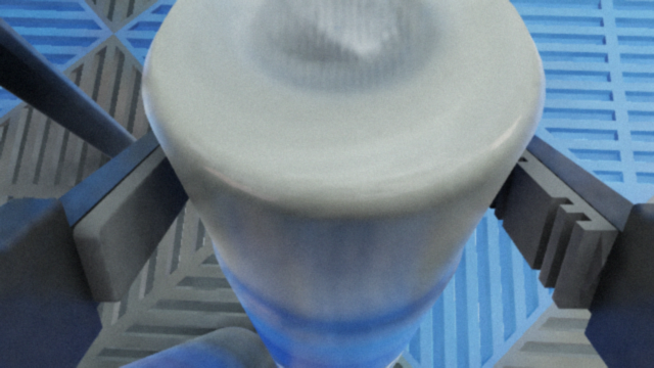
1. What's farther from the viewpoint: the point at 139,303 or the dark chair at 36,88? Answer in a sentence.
It would be the point at 139,303.
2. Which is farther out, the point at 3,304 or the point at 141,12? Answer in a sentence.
It would be the point at 141,12.
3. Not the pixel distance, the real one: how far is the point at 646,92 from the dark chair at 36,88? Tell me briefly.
Estimated: 16.7 inches.
